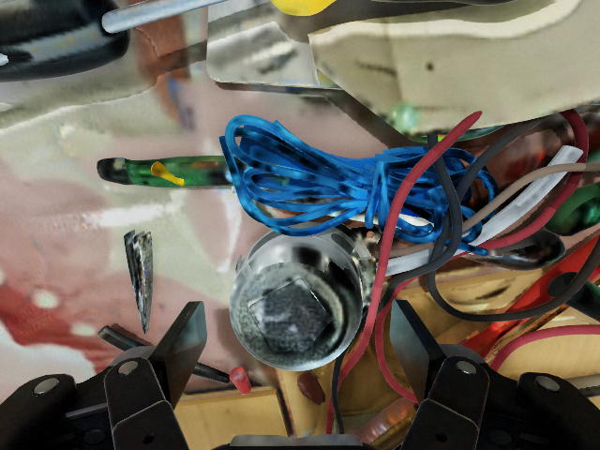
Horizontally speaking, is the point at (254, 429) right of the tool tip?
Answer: No
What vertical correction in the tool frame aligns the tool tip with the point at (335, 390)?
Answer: Down 0.083m
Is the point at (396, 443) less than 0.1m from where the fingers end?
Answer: No
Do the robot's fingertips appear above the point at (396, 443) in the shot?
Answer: Yes
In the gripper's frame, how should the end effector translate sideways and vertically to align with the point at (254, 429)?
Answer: Left 0.036m, then down 0.145m
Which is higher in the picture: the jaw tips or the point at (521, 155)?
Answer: The point at (521, 155)
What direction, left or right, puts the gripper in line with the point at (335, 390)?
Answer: Right
